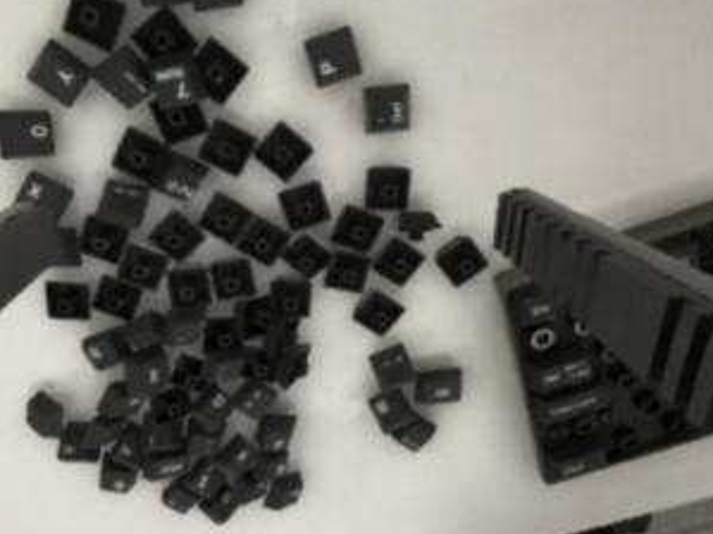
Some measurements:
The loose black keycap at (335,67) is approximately 1.9 cm in width.
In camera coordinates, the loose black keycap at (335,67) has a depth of 17.0 cm.
